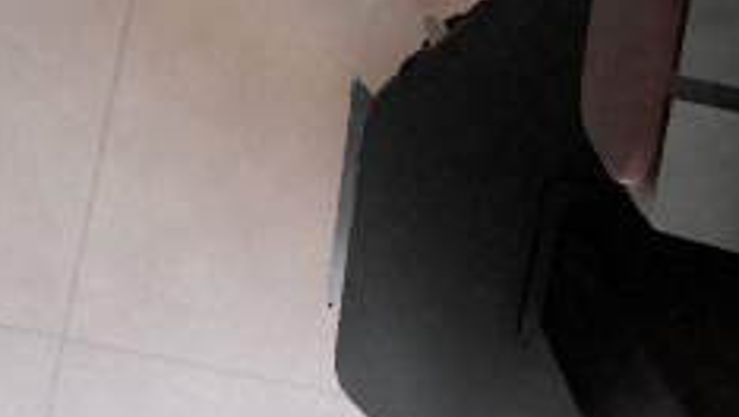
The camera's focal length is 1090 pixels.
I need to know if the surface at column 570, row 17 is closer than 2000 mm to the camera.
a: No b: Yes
b: Yes
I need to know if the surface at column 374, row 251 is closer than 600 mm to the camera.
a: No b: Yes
a: No
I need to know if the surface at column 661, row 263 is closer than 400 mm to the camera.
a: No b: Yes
a: No
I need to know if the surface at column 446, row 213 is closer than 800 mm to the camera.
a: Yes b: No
b: No
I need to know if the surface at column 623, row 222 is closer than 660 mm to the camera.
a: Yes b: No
b: No
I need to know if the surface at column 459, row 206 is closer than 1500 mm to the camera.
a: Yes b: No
a: Yes
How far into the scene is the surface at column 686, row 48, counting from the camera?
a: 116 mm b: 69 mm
a: 116 mm
